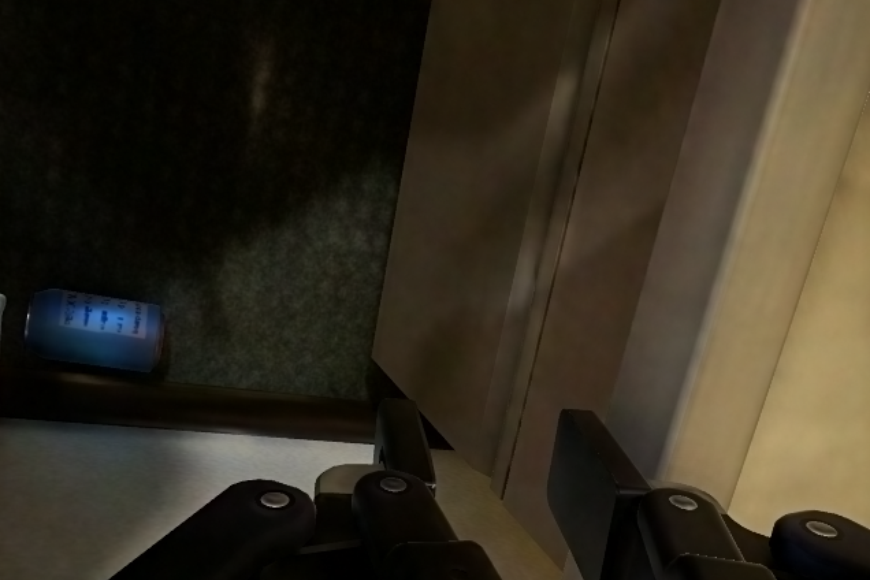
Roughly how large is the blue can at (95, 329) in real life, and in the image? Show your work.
True size ≈ 12.1 cm
Opposite edges: (26, 319), (162, 340)
Apparent size = sqrt((162 - 26)^2 + (340 - 319)^2) = 138 px
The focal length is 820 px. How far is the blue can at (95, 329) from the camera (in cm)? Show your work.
Distance from the camera = focal length * true size / apparent size = 820 * 12.1 / 138 = 71.9 cm
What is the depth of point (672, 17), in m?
0.40
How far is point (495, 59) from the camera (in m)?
0.59
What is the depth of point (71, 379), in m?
0.82
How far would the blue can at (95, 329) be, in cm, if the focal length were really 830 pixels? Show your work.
Distance from the camera = focal length * true size / apparent size = 830 * 12.1 / 138 = 72.8 cm
